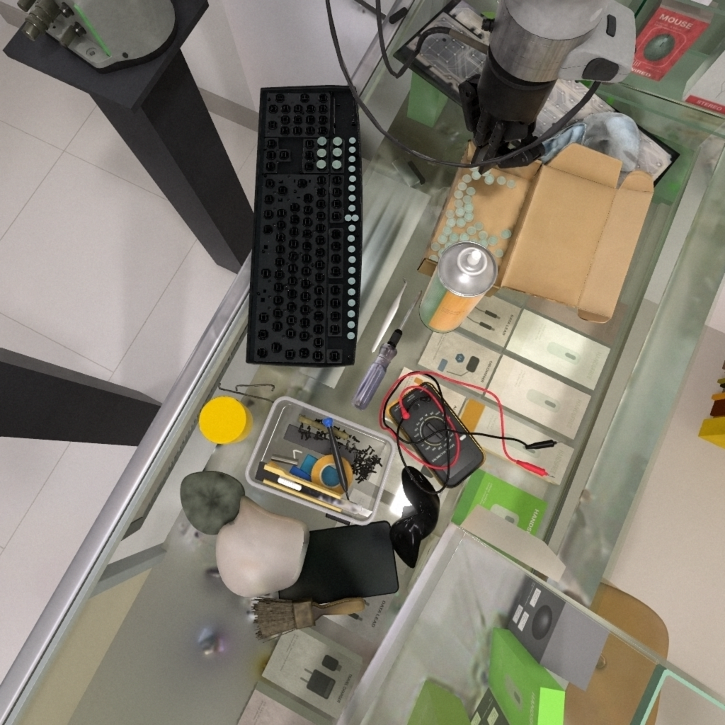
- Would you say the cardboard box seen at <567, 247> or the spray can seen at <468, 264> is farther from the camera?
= cardboard box
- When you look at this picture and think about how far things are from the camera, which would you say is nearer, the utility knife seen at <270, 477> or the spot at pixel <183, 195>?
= utility knife seen at <270, 477>
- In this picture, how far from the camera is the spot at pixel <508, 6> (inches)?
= 15.7
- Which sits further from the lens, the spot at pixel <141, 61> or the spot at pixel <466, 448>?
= spot at pixel <141, 61>
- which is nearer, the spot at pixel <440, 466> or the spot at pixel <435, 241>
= spot at pixel <440, 466>
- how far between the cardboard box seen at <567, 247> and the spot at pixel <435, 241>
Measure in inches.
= 7.0
